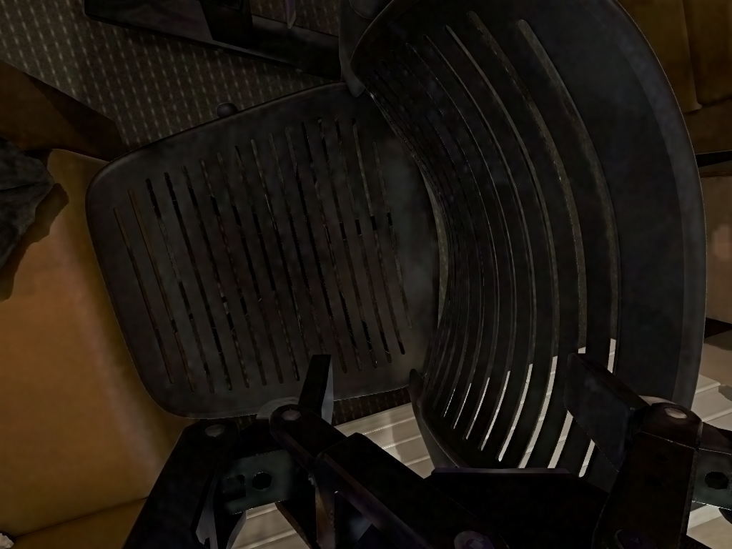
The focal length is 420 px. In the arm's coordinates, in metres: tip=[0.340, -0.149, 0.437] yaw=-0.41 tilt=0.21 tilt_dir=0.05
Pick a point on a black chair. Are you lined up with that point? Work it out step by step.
Black chair: at (665, 269)
Spot straight below the gripper: (323, 247)
Offset right in the image ≈ 0.200 m
Offset up in the image ≈ 0.018 m (as if seen from straight overhead; perspective puts the point's pixel below the landing spot)
Image right, in the arm's axes = (cos(yaw), sin(yaw)) = (cos(-0.41), sin(-0.41)) = (0.917, -0.399)
Image up, in the arm's axes = (-sin(yaw), cos(yaw)) = (0.399, 0.917)
Move = offset right * image right + offset up * image up = 0.200 * (0.917, -0.399) + 0.018 * (0.399, 0.917) = (0.191, -0.063) m
New position = tip + move = (0.340, -0.149) + (0.191, -0.063) = (0.531, -0.212) m
Length of the move = sqrt(0.191^2 + (-0.063)^2) = 0.201 m
Lined up (within 0.02 m)? 0.201 >= 0.02, so no
